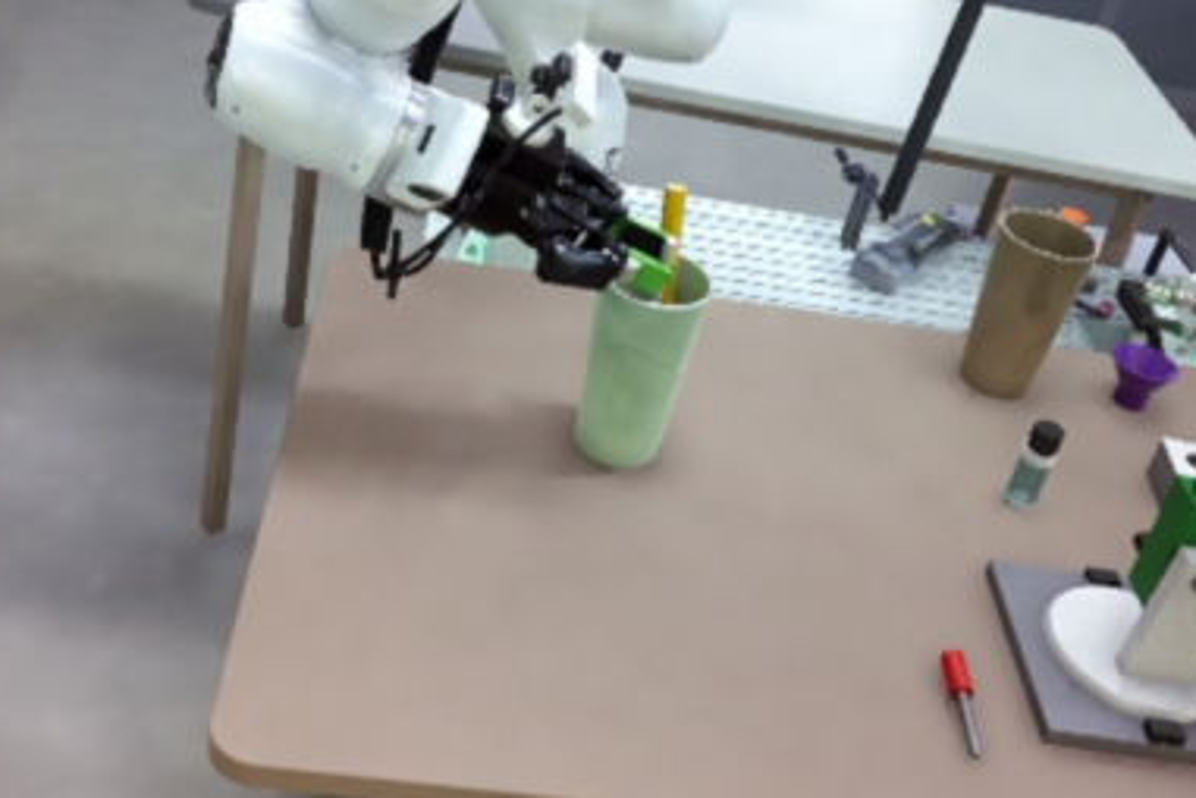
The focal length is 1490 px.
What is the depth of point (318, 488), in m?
1.094
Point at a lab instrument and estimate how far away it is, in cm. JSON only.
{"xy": [1166, 680], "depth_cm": 103.9}
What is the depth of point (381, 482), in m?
1.113
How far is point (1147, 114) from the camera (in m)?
2.156
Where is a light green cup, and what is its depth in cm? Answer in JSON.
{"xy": [645, 337], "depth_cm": 110.8}
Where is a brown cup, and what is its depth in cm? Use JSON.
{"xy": [1043, 271], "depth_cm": 129.3}
